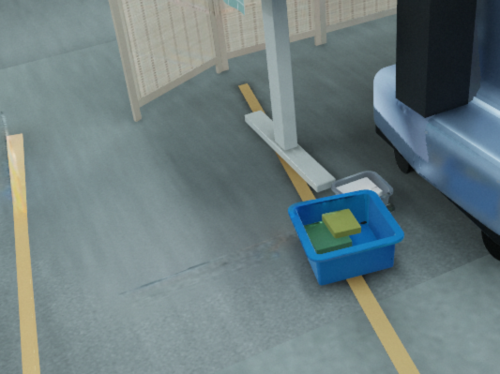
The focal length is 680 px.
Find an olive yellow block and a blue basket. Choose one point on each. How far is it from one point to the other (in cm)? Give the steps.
Olive yellow block: pixel (345, 222), depth ~ 186.7 cm
Blue basket: pixel (340, 266), depth ~ 176.1 cm
Offset in the image plane ~ 11.2 cm
Depth offset = 186.7 - 176.1 = 10.6 cm
Distance = sqrt(offset in the image plane**2 + depth offset**2) = sqrt(11.2**2 + 10.6**2) = 15.4 cm
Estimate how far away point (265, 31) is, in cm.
211.9
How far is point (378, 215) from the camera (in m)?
1.863
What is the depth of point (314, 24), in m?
3.038
